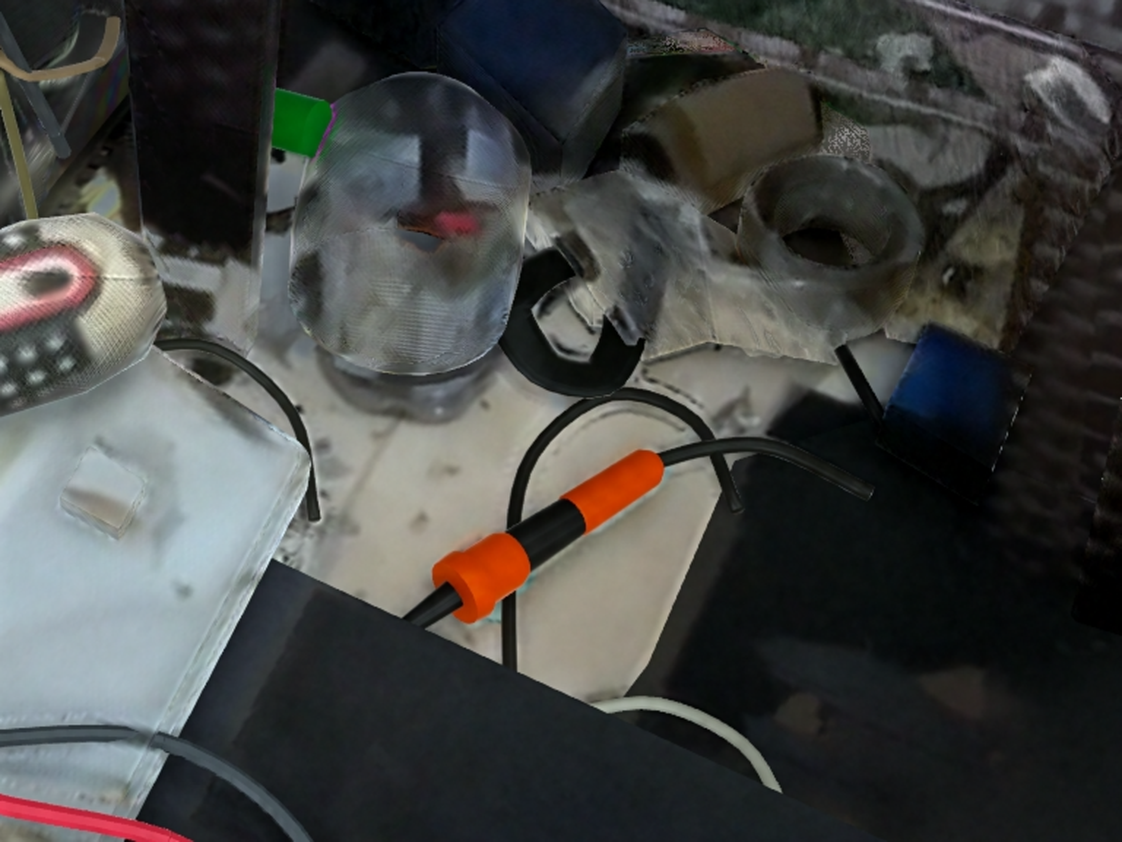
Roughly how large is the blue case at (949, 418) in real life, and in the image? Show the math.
Actual size ≈ 7.4 cm
Opposite edges: (924, 473), (984, 343)
Size in the image = √((984 - 924)² + (473 - 343)²) = 143 px
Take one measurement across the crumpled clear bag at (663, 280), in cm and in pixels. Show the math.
Actual size ≈ 15.0 cm
Opposite edges: (536, 193), (776, 358)
Size in the image = √((776 - 536)² + (358 - 193)²) = 291 px
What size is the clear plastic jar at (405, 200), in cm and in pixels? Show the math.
Actual size ≈ 14.3 cm
Opposite edges: (392, 76), (425, 374)
Size in the image = √((425 - 392)² + (374 - 76)²) = 300 px
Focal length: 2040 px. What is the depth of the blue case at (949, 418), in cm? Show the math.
Depth = focal length × actual size / size in the image = 2040 × 7.4 / 143 = 105.6 cm
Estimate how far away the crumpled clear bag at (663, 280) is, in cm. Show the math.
Depth = focal length × actual size / size in the image = 2040 × 15.0 / 291 = 105.2 cm
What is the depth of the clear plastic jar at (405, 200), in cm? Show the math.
Depth = focal length × actual size / size in the image = 2040 × 14.3 / 300 = 97.2 cm
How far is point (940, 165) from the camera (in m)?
1.076
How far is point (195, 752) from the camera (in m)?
0.430
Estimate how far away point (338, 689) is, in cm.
46.7
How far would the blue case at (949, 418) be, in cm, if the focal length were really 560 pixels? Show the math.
Depth = focal length × actual size / size in the image = 560 × 7.4 / 143 = 29.0 cm
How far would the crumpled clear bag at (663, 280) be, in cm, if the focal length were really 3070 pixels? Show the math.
Depth = focal length × actual size / size in the image = 3070 × 15.0 / 291 = 158.2 cm
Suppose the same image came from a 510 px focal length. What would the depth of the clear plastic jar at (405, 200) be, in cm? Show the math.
Depth = focal length × actual size / size in the image = 510 × 14.3 / 300 = 24.3 cm
